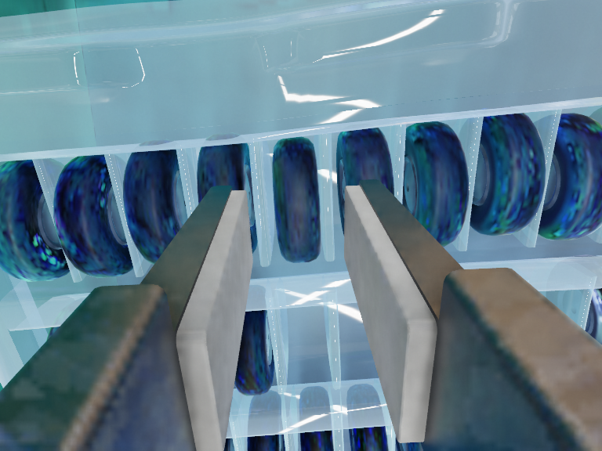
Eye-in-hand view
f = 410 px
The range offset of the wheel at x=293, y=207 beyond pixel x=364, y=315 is fifty-five millimetres.
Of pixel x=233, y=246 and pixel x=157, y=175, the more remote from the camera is pixel x=157, y=175.
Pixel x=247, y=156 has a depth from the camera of one hundred forty-three millimetres.
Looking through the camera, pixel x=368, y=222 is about sixty-six millimetres away.
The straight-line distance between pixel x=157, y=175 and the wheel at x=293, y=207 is forty-two millimetres.
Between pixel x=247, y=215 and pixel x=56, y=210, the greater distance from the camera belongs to pixel x=56, y=210.
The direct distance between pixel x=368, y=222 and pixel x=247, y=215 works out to twenty-eight millimetres.
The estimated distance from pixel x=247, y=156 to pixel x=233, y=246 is eighty-five millimetres.
